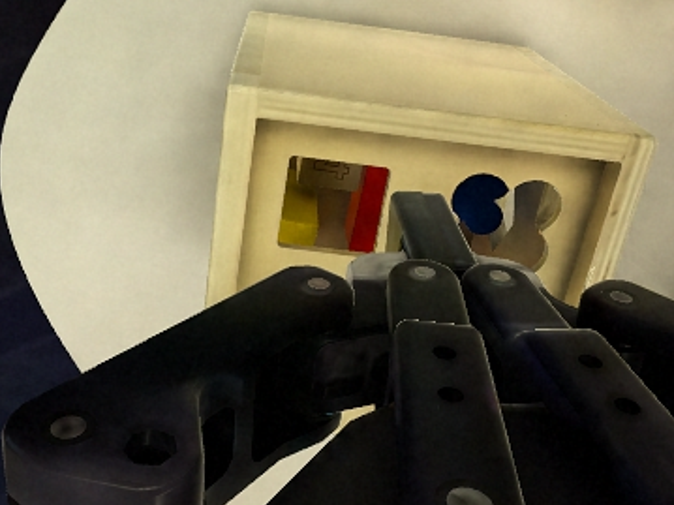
<question>If I'm looking through this camera, how far away is the spot at pixel column 492, row 321?</question>
<answer>4.7 inches</answer>
<question>please estimate depth for the spot at pixel column 626, row 213</question>
<answer>10.2 inches</answer>
<question>Please report the distance between the lens and the spot at pixel column 346, row 359.</question>
<answer>4.9 inches</answer>
<question>Does the spot at pixel column 42, row 336 appear closer to the camera than the spot at pixel column 500, row 278 in this picture? Return a boolean.</question>
<answer>false</answer>
<question>Measure the spot at pixel column 626, row 213 to the spot at pixel column 492, row 321, straight line.</question>
<answer>6.3 inches</answer>
<question>Tell me how far it is between the spot at pixel column 346, row 359 and the spot at pixel column 500, row 278.</question>
<answer>1.2 inches</answer>
<question>Which one is closer to the lens, the spot at pixel column 87, row 355 or the spot at pixel column 301, row 331, in this image?</question>
<answer>the spot at pixel column 301, row 331</answer>
